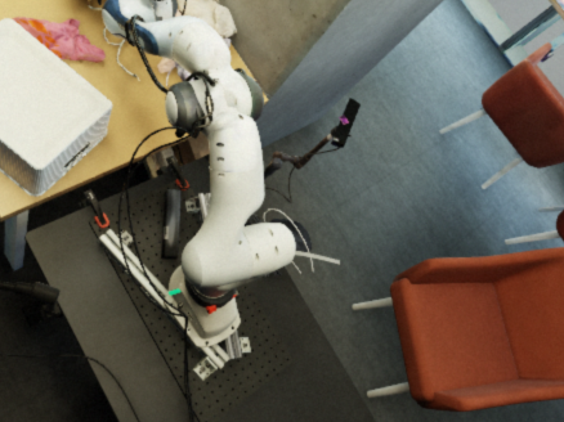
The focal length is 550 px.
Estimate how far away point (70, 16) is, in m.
1.712
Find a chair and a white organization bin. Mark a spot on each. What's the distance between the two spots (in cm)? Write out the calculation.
Chair: pixel (452, 302), depth ≈ 221.6 cm
White organization bin: pixel (41, 102), depth ≈ 140.4 cm
Offset in the image plane ≈ 150.0 cm
Depth offset = 221.6 - 140.4 = 81.2 cm
Straight-line distance = √(offset in the image plane² + depth offset²) = √(150.0² + 81.2²) = 170.6 cm
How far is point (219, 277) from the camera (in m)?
1.110
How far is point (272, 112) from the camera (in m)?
2.127
